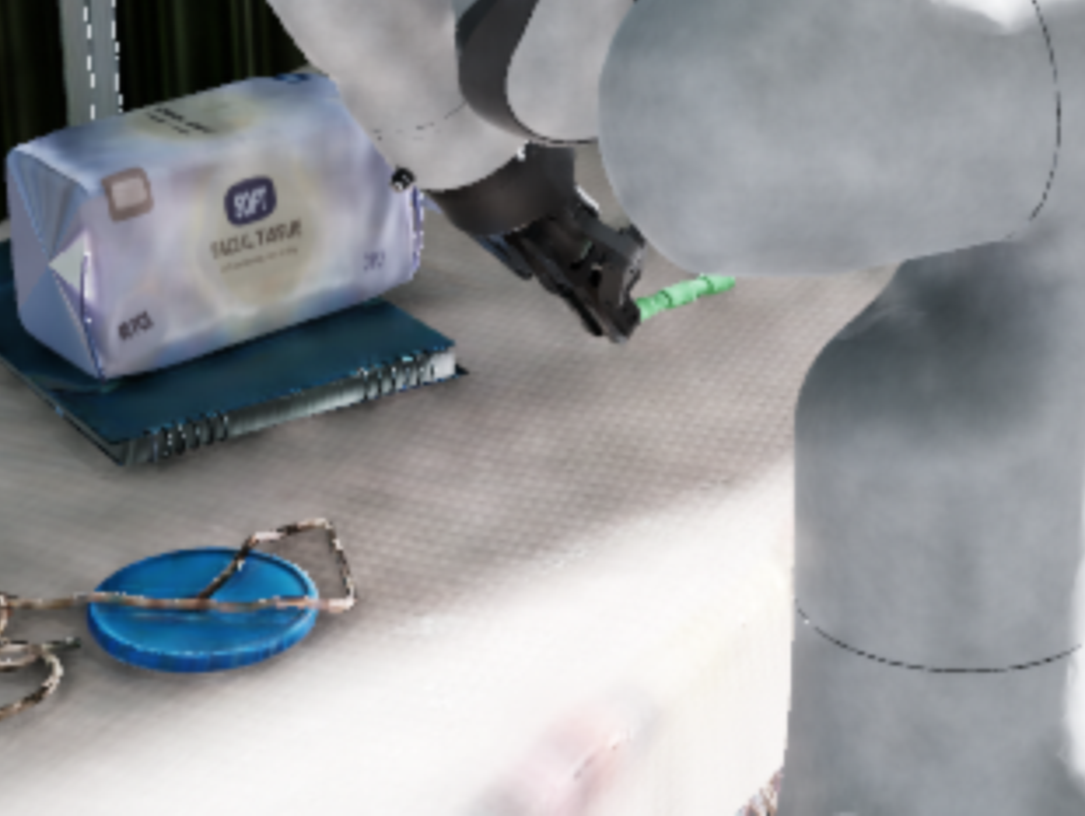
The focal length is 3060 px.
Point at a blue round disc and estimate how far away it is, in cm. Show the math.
Pixel: (218, 639)
Endpoints: (91, 636), (300, 640)
Apparent span = √((300 - 91)² + (640 - 636)²) = 209 px
Physical span ≈ 9.4 cm
Depth = focal length · physical span / apparent span = 3060 · 9.4 / 209 = 137.6 cm
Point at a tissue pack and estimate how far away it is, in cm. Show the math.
Pixel: (106, 211)
Endpoints: (180, 98), (251, 339)
Apparent span = √((251 - 180)² + (339 - 98)²) = 251 px
Physical span ≈ 14.0 cm
Depth = focal length · physical span / apparent span = 3060 · 14.0 / 251 = 170.7 cm
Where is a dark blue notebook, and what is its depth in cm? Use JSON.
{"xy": [166, 408], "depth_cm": 158.7}
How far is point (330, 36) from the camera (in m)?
1.401
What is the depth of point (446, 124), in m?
1.439
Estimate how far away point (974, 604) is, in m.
1.024
